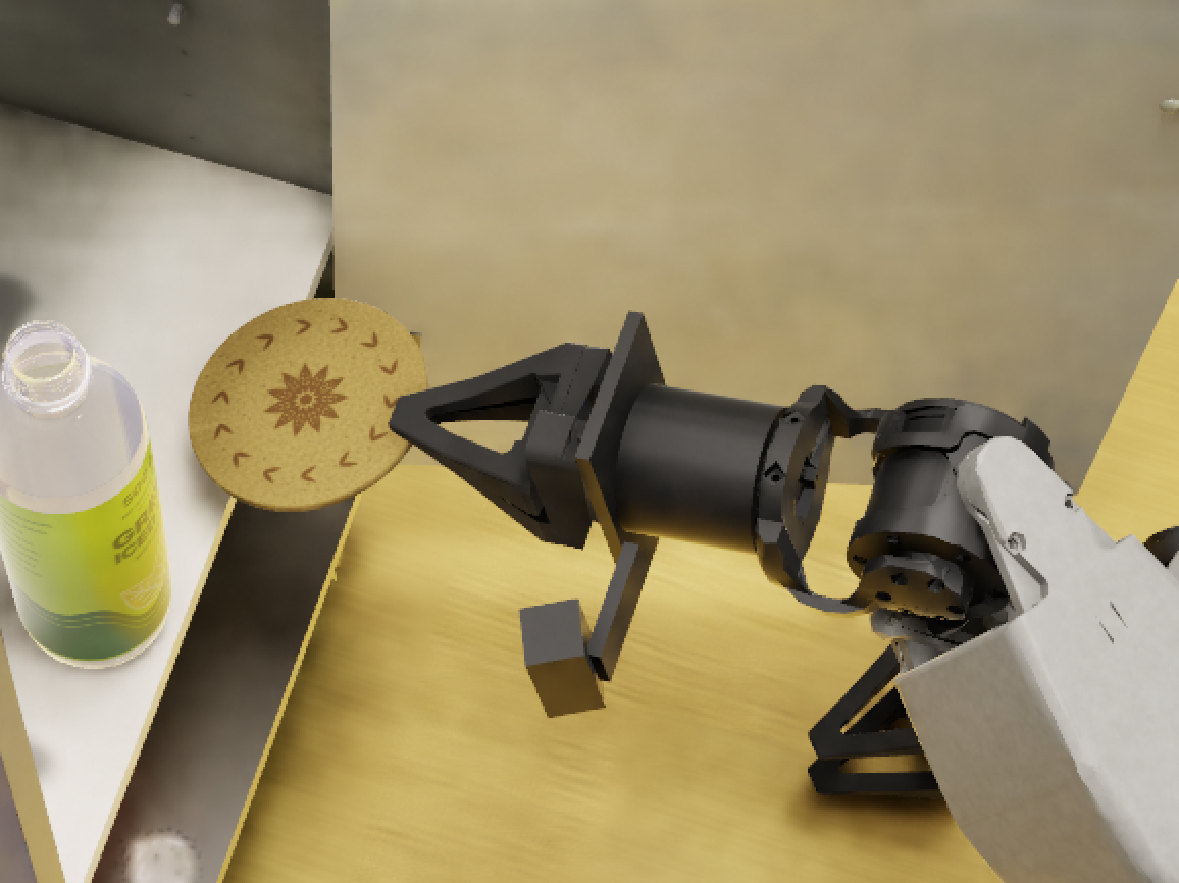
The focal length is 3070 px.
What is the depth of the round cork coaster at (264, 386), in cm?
120.8
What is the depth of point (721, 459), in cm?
112.7
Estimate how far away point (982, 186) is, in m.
1.236
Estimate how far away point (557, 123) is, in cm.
120.3
